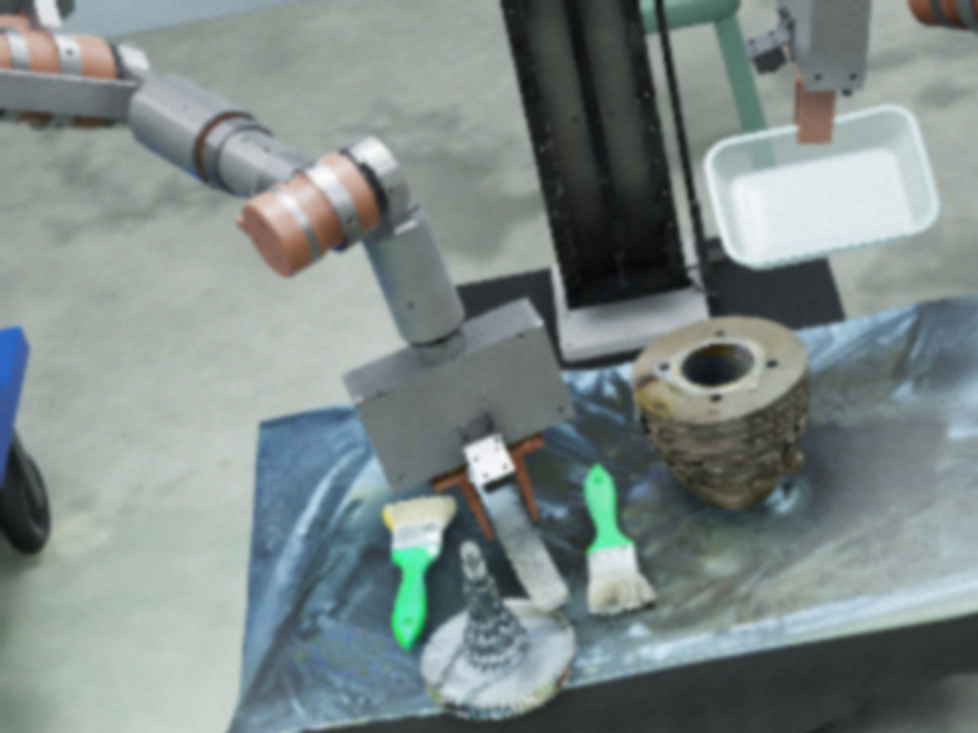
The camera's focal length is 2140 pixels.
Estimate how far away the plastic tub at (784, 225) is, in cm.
164.4
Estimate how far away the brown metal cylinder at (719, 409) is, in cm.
165.0
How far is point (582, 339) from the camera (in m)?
2.40
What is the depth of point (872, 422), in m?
1.69
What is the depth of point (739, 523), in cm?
162.0
